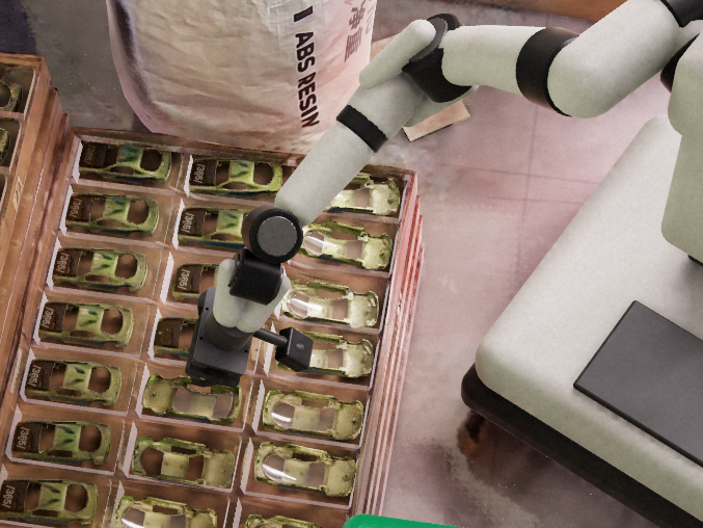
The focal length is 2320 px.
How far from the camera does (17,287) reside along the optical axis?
2929mm

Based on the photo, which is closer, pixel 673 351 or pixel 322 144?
pixel 322 144

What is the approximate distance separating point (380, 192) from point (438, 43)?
44.2 cm

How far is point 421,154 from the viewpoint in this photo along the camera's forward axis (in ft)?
10.93

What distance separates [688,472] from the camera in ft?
9.47

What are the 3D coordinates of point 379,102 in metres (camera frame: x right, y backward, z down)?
(0.032, -2.678, -0.187)

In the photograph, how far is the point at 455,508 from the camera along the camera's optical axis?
3.08 m

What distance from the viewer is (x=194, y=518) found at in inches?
111.72

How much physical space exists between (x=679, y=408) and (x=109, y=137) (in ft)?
2.72

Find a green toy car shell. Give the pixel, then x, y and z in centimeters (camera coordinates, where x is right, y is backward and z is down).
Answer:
[171,323], at (-22.8, -295.1, 7.6)

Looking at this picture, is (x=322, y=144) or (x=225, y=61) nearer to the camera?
(x=322, y=144)

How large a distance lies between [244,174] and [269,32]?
0.21 meters

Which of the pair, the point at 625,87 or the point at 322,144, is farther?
the point at 322,144

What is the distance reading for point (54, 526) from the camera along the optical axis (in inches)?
111.81

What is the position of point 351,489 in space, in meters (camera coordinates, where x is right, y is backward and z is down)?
(0.000, -2.847, 0.276)

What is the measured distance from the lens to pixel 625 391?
9.607ft

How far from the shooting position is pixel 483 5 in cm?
345.2

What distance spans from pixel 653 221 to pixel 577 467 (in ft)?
1.11
